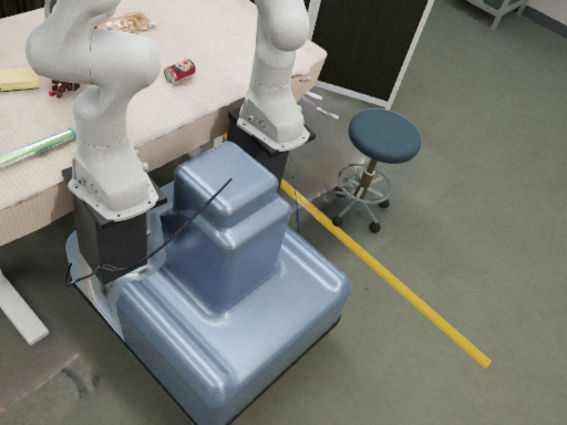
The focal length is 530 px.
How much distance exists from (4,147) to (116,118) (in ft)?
1.272

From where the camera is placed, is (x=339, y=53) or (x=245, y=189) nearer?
(x=245, y=189)

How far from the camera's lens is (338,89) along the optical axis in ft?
9.524

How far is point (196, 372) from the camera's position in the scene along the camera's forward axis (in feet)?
4.576

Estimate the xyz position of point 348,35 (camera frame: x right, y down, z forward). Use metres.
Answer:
(0.326, -0.888, 2.683)

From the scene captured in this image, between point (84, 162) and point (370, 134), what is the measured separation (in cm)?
117.6

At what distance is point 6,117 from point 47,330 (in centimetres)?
74.2

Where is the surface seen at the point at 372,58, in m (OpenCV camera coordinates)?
(0.457, -0.792, 2.738)

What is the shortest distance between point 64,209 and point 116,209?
23.2cm

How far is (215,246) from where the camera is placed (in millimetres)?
1343

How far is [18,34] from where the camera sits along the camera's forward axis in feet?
5.403

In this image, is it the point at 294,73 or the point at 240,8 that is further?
the point at 240,8

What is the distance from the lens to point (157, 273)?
5.197 ft

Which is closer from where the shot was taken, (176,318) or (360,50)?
(176,318)

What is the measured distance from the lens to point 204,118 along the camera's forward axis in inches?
61.91

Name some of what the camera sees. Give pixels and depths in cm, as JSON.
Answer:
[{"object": "red drink can", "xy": [183, 71], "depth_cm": 160.6}, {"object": "stool", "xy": [370, 126], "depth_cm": 209.6}]

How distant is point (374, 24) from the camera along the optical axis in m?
2.610

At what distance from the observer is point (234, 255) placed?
52.82 inches
